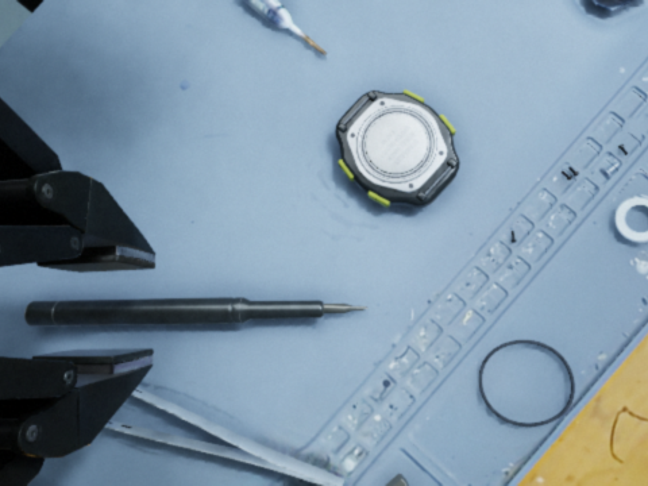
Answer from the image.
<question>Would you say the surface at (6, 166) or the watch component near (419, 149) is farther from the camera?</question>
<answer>The watch component near (419, 149)</answer>
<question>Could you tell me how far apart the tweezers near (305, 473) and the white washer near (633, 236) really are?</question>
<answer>147 millimeters</answer>
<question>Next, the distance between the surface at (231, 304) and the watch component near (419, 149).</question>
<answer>92 millimeters</answer>
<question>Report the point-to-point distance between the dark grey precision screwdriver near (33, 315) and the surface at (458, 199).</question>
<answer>173 millimeters</answer>
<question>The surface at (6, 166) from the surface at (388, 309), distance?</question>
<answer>129 millimeters</answer>
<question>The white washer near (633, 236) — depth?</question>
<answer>176 millimeters</answer>
